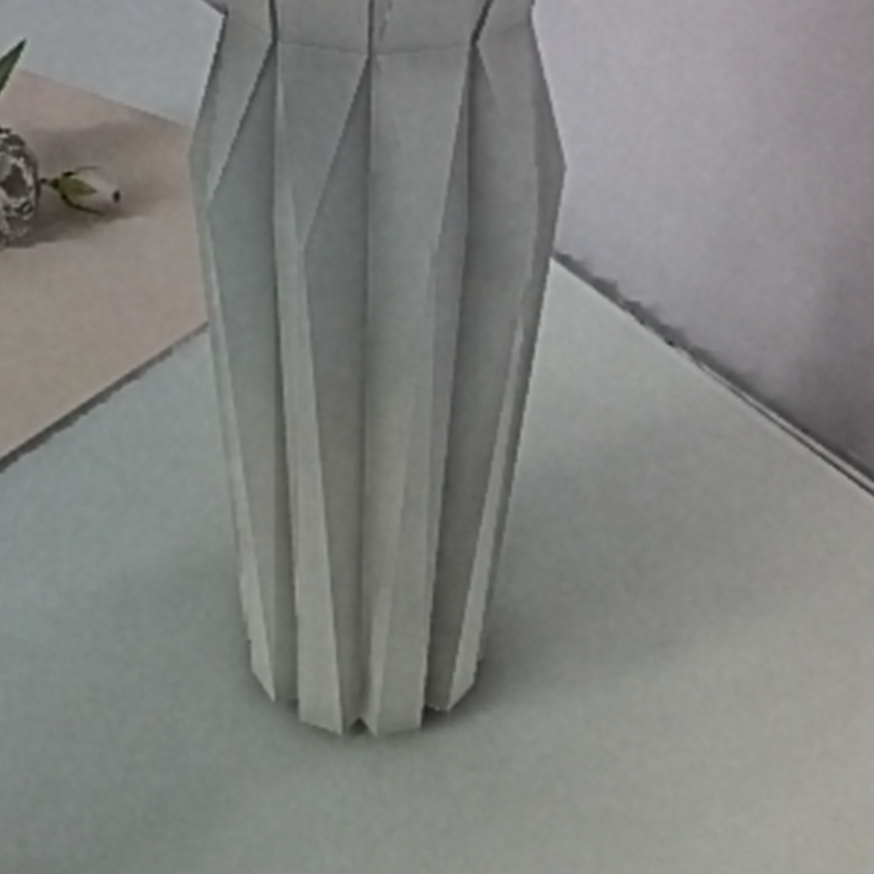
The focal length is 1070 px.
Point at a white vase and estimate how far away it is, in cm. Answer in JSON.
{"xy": [343, 276], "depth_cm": 21.8}
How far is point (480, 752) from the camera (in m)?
0.321
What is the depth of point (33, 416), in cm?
43.5
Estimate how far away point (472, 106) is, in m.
0.204
